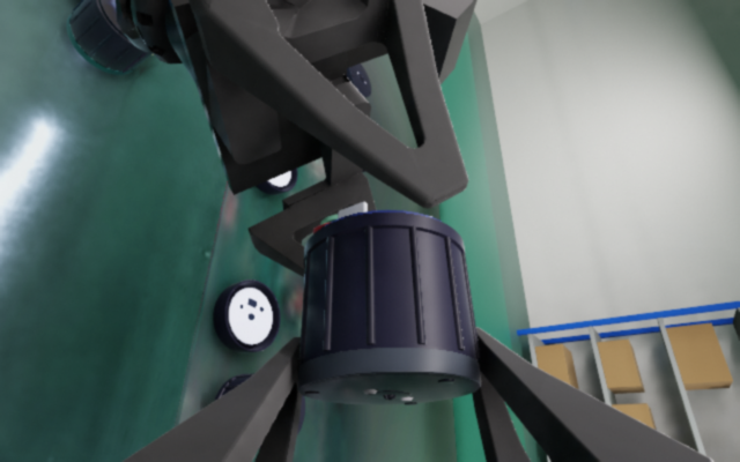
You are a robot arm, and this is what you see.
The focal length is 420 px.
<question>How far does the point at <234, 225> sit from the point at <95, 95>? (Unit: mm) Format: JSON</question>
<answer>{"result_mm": 159}</answer>
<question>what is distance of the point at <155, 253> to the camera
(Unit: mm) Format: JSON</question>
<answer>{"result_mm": 344}</answer>
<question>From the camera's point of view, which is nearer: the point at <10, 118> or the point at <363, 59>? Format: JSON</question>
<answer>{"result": "point at <363, 59>"}</answer>
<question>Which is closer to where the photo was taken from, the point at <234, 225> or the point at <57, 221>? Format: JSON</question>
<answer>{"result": "point at <57, 221>"}</answer>
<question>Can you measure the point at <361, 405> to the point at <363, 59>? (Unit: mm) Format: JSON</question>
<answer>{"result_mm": 433}</answer>
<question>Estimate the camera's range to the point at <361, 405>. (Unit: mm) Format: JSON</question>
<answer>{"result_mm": 521}</answer>
